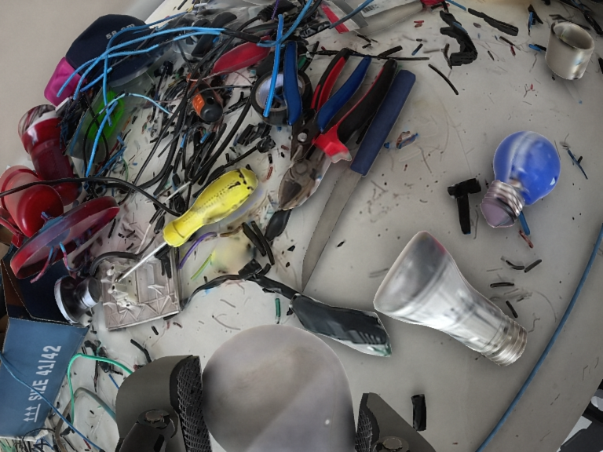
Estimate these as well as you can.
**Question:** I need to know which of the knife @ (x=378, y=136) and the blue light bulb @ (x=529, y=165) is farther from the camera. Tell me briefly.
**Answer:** That would be the knife.

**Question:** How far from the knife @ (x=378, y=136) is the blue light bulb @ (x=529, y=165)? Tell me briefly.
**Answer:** Approximately 11.0 centimeters.

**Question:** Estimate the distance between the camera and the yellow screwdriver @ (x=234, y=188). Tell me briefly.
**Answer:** I'd say 22.5 centimeters.

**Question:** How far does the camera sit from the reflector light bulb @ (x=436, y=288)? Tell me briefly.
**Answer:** It's about 13.8 centimeters away.

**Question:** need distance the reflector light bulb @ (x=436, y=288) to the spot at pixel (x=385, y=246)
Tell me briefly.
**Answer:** I'd say 6.4 centimeters.

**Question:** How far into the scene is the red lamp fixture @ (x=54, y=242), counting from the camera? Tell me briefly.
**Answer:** About 20.4 centimeters.

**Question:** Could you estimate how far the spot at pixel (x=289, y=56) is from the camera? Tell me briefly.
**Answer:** Looks like 23.4 centimeters.

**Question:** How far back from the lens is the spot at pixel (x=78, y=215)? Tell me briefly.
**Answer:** It's about 20.0 centimeters away.

